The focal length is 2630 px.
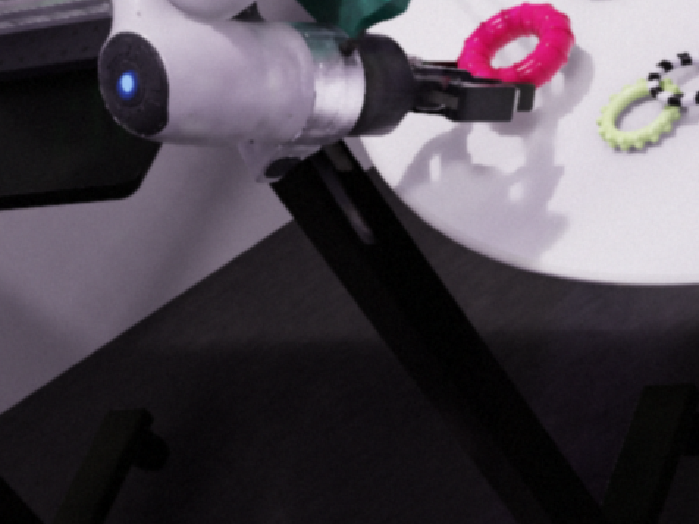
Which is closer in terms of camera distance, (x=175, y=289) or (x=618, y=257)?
(x=618, y=257)

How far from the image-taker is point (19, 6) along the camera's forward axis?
240.3 centimetres

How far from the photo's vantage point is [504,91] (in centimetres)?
191.5

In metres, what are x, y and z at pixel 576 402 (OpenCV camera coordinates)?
(0.292, 0.182, 3.385)

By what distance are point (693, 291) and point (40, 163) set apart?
1347 mm

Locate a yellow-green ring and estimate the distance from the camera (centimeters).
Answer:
(668, 115), 190.9 centimeters

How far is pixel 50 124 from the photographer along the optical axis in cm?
232.1

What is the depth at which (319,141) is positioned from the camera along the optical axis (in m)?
1.871

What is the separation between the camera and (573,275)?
1.858m

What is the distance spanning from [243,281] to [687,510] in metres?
0.984

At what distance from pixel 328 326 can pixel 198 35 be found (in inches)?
78.03

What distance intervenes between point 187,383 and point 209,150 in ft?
1.128

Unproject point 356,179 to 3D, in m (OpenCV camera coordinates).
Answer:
(0.007, -0.082, 2.631)

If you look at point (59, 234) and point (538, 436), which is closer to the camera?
point (538, 436)

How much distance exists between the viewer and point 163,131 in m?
1.777

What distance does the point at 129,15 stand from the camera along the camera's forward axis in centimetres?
178.6

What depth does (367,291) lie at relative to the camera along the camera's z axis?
8.775ft

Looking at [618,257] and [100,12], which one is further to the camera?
[100,12]
